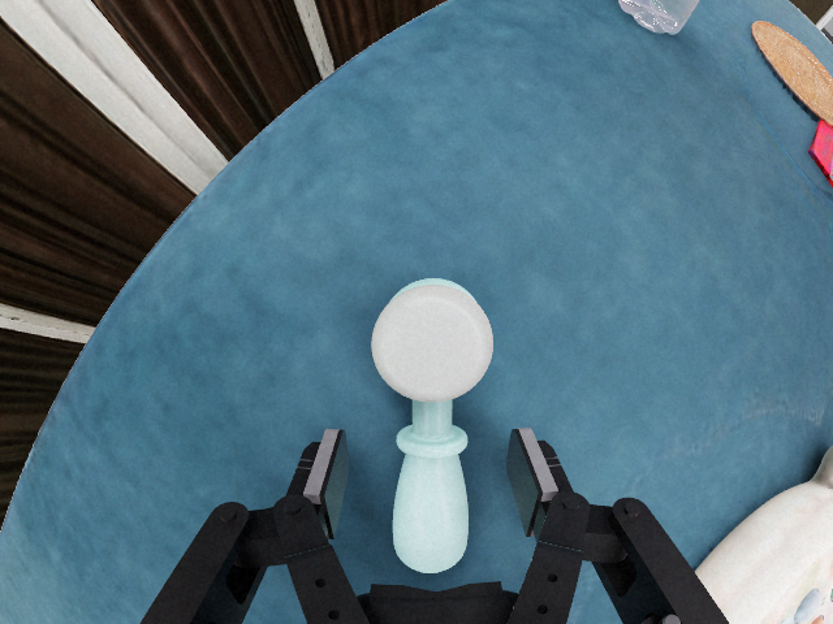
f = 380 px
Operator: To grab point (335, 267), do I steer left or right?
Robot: left
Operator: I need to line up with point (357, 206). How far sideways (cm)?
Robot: 3.5 to the left
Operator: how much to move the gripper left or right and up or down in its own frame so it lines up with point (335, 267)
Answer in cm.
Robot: 4.4 to the left; 5.6 up
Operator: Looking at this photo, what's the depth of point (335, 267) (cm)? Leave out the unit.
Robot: 18.4
